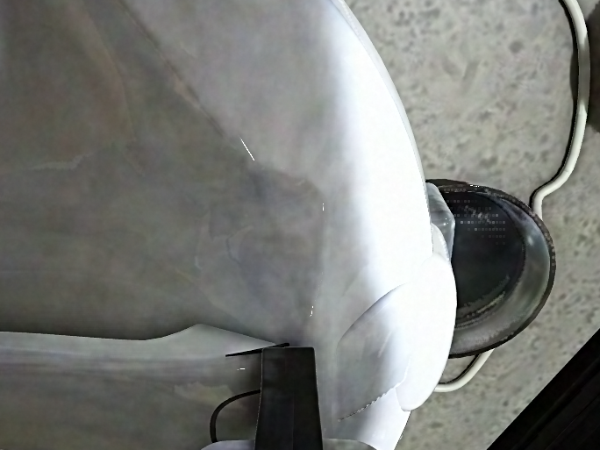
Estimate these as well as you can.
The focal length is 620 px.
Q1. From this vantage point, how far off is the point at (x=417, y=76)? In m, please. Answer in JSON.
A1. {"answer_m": 0.383}

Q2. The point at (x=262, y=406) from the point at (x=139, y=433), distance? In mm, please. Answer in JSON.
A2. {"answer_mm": 38}

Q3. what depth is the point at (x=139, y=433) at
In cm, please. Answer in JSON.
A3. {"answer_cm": 14.0}

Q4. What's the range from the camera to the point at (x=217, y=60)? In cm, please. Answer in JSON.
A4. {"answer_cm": 13.0}

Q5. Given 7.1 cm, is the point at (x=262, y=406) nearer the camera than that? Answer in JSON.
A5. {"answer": false}

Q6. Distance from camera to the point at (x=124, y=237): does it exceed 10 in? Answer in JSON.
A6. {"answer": false}

